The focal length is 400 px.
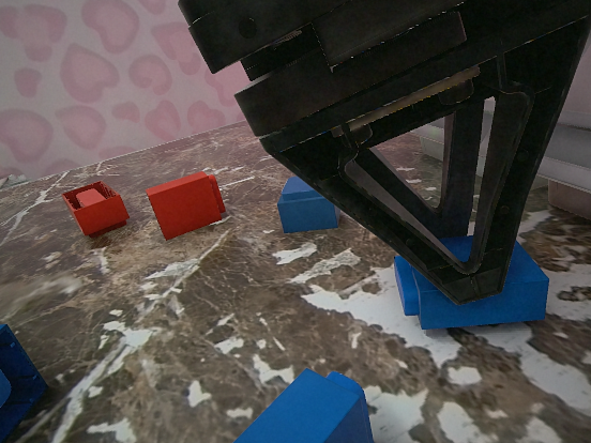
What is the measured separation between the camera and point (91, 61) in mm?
576

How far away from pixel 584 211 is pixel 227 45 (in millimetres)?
186

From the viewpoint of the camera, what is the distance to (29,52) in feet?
1.787

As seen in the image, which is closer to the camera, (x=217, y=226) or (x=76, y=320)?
(x=76, y=320)

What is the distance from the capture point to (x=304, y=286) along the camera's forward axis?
0.598ft

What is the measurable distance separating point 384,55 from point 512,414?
98 millimetres

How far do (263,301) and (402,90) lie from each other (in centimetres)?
12.3

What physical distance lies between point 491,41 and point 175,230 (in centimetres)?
22.3

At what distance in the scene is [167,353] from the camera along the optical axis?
160 mm

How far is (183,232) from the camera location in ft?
0.865

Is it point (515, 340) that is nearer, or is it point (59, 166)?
point (515, 340)

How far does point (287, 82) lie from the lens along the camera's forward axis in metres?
0.079

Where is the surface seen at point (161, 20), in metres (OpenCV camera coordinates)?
(-0.196, -0.293, 0.598)

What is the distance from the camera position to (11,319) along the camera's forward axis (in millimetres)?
211

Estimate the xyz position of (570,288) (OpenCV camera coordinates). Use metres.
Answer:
(0.101, 0.025, 0.145)

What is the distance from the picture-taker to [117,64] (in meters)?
0.590

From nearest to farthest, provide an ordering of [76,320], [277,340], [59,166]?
[277,340] < [76,320] < [59,166]

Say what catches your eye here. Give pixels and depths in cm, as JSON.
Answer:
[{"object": "red toy brick", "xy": [187, 208], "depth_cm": 26.0}]
